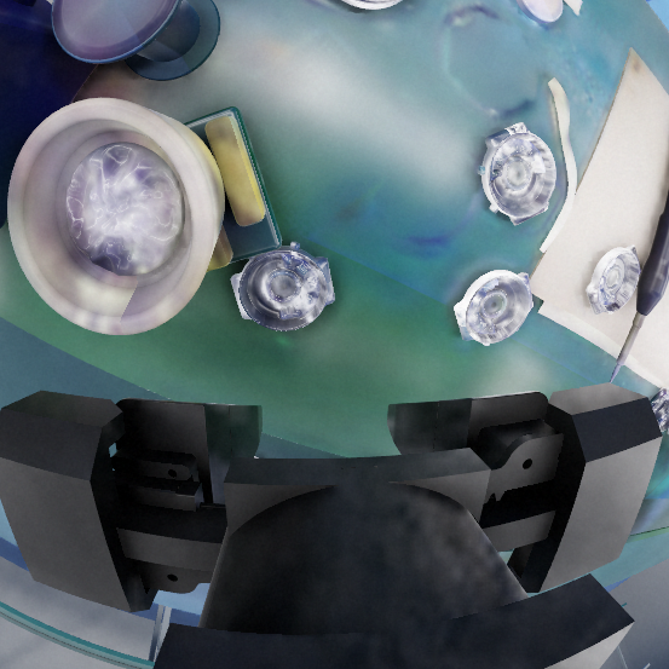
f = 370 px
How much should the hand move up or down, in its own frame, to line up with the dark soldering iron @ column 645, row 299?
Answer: 5.0cm up.
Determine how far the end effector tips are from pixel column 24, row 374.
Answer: 23.3cm.
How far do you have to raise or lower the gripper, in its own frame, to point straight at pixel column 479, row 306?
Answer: 4.6cm up.
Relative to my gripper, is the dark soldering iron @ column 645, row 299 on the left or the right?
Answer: Right.
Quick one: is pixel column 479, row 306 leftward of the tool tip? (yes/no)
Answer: No.
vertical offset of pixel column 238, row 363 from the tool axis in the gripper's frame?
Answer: 1.2cm up.
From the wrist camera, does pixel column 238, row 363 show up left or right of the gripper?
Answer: Left.
